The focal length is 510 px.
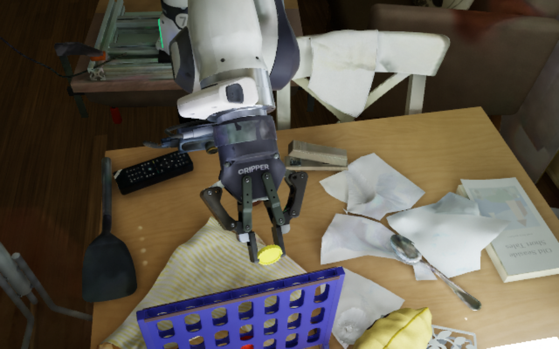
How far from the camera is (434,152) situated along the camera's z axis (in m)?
1.140

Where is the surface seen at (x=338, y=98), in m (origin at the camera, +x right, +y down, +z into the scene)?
(0.139, -0.180, 1.201)

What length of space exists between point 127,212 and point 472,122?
2.658 ft

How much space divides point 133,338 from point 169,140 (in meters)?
0.332

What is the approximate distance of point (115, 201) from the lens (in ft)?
3.422

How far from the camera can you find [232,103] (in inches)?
22.20

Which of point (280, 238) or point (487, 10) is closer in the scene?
point (280, 238)

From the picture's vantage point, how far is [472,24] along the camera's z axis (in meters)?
1.683

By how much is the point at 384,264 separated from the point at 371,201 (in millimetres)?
137

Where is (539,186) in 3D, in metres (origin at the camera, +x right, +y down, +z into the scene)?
(1.050, 0.048, 2.058)

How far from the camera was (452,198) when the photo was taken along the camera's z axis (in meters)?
1.015

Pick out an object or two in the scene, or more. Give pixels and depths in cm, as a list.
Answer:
- yellow disc [270, 255]: 62.2 cm
- white towel [355, 64]: 117.6 cm
- spatula [101, 279]: 90.5 cm
- napkin [387, 198]: 102.1 cm
- white crumpled paper [353, 234]: 96.2 cm

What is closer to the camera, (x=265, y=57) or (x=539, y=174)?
(x=265, y=57)

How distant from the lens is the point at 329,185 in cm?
107.0

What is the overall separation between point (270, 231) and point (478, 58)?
1.182 metres

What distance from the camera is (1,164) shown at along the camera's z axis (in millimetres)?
2133

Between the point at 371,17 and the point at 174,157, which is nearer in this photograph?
the point at 174,157

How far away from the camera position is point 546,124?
6.448 feet
